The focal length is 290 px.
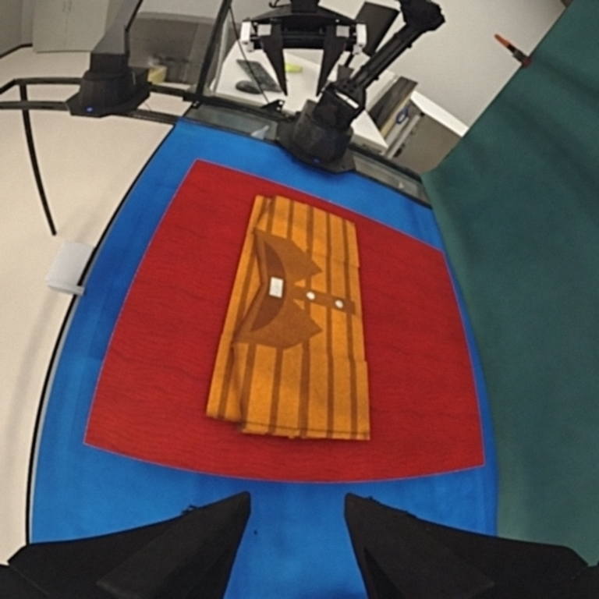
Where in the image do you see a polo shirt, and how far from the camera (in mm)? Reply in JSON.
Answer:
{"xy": [313, 328], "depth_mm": 299}

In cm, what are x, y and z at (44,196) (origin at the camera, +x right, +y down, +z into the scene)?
(-103.2, -41.6, 82.3)

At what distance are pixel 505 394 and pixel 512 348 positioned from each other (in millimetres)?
92

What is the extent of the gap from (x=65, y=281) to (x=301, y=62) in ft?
5.633

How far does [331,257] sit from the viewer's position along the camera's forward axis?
0.363 metres

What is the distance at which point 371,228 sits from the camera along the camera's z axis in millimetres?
459

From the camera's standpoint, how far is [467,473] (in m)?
0.377

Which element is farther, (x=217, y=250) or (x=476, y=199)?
(x=476, y=199)

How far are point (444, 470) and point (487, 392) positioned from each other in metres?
0.287

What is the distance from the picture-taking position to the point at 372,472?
0.256m

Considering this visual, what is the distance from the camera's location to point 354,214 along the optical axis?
0.461 meters

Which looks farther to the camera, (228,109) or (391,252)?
(228,109)

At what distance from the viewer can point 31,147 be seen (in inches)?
24.37

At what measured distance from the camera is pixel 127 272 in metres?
0.337

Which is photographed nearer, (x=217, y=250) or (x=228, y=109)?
(x=217, y=250)

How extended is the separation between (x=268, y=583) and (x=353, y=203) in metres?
0.672

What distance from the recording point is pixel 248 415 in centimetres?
22.7

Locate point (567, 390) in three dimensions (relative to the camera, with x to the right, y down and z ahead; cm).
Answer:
(46.0, 15.6, 33.8)
